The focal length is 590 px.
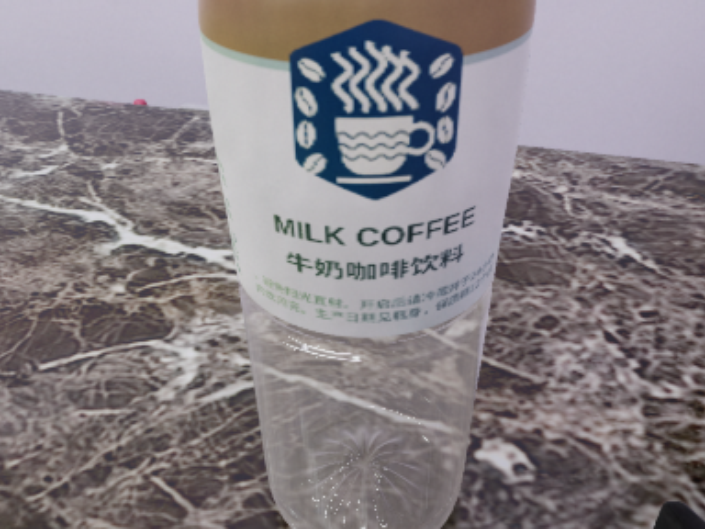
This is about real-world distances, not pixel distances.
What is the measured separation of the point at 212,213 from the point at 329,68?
0.223 metres

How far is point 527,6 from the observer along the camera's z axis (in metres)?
0.083

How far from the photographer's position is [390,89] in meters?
0.076

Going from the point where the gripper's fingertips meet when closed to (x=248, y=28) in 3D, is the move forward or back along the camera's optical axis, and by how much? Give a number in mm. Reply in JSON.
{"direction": "back", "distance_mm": 19}

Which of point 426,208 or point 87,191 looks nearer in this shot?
point 426,208

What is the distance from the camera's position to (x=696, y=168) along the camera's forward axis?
0.320 m

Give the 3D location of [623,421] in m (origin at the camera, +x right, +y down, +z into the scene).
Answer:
(0.084, 0.049, 0.187)

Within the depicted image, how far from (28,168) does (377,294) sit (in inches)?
11.99

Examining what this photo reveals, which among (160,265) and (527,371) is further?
(160,265)

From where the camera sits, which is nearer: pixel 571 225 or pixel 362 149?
pixel 362 149

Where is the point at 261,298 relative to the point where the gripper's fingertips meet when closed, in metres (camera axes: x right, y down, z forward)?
(-0.015, -0.039, 0.011)

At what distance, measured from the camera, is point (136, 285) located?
24.4 cm

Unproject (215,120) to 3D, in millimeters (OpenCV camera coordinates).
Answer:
(-22, -23, 93)

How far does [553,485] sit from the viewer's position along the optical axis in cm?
16.9

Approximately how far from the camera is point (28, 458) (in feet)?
0.582

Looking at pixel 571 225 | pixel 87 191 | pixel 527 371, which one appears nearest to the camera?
pixel 527 371

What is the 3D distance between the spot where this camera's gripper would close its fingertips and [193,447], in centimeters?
9.8

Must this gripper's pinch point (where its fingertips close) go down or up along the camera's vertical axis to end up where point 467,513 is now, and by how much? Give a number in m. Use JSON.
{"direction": "down", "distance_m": 0.022}

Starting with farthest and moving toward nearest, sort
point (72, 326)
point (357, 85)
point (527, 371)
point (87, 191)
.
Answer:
point (87, 191)
point (72, 326)
point (527, 371)
point (357, 85)

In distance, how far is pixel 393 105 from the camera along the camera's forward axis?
77 millimetres

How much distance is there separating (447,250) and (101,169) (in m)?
0.283

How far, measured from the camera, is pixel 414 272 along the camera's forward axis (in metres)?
0.095

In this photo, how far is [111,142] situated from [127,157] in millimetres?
26

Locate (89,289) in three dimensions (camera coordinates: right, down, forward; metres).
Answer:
(-0.108, 0.010, 0.243)

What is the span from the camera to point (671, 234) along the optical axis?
270mm

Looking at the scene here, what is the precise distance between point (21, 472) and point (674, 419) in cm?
19.9

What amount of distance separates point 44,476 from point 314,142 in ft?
0.484
